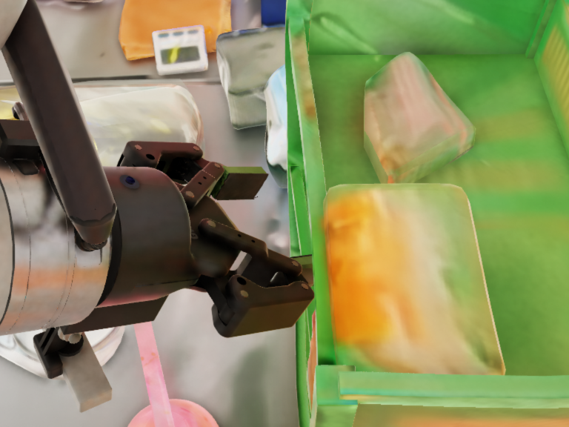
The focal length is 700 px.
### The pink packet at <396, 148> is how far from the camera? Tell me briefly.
Looks like 41.9 cm.

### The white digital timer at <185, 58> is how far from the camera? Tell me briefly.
Looks like 93.8 cm.

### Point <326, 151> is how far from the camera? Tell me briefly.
Looks like 43.8 cm.

